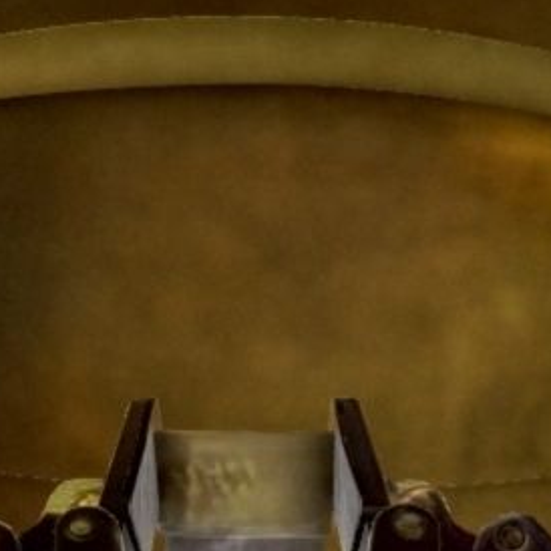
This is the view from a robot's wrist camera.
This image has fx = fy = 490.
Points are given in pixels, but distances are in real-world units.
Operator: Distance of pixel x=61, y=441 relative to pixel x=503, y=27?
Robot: approx. 22.5 cm
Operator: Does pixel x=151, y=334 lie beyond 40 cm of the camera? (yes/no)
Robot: no
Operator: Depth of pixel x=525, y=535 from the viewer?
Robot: approx. 6.9 cm
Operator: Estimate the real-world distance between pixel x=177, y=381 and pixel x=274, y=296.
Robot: approx. 5.2 cm
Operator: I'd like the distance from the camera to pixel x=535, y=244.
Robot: approx. 20.4 cm
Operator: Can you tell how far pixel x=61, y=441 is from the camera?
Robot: approx. 18.6 cm
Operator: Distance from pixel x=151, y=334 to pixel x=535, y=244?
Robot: approx. 17.5 cm
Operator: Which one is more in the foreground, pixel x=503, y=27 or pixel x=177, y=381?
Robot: pixel x=503, y=27
